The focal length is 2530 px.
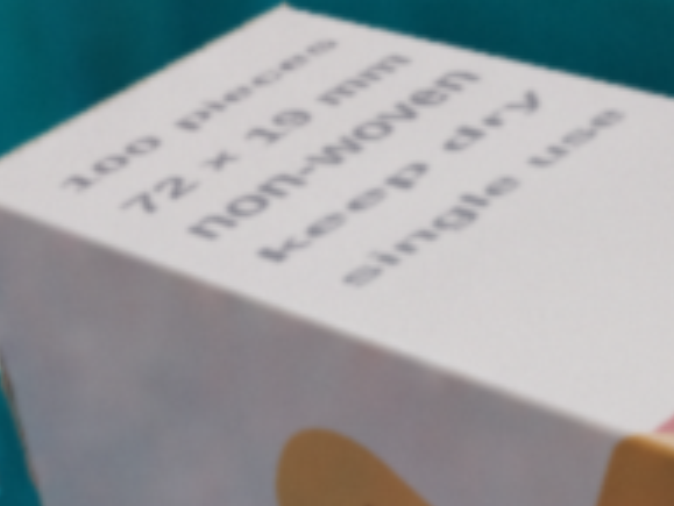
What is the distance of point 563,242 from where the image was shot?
203 millimetres

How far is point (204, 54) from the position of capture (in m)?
0.253

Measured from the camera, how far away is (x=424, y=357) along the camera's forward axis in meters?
0.191

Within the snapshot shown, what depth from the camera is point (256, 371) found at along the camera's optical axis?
0.687 feet

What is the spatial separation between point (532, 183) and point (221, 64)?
4.8 centimetres

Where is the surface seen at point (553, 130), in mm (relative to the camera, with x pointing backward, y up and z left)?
(-222, 11, -19)

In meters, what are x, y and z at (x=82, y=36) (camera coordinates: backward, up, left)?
(-0.315, 0.027, 0.032)

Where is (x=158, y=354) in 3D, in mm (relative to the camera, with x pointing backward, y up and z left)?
(-221, -9, 16)

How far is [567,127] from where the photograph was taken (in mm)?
222

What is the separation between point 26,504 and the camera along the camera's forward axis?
0.314 meters

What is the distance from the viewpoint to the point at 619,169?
0.213 meters

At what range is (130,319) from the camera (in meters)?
0.222

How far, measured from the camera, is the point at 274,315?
0.204m
